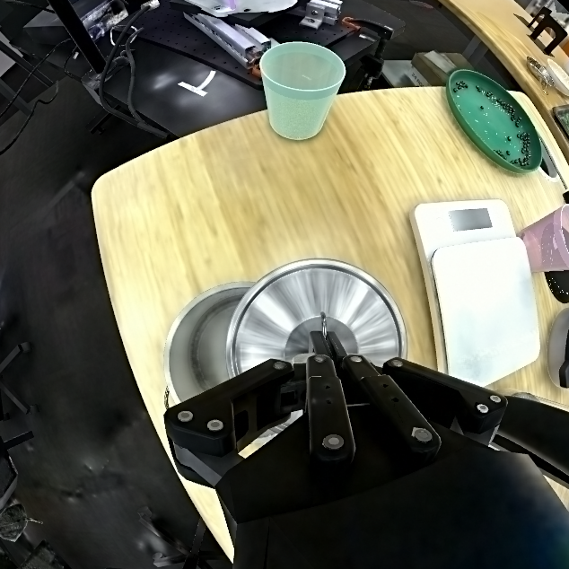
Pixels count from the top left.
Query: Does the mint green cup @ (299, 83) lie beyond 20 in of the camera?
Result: Nope.
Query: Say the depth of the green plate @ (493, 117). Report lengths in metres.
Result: Looks like 0.299 m.
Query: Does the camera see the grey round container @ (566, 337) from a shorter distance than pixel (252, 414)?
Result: Nope.
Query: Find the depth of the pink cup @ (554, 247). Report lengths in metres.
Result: Estimated at 0.208 m.
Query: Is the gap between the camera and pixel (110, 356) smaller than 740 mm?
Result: Nope.
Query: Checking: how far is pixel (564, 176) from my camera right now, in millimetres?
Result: I'd say 302 mm.
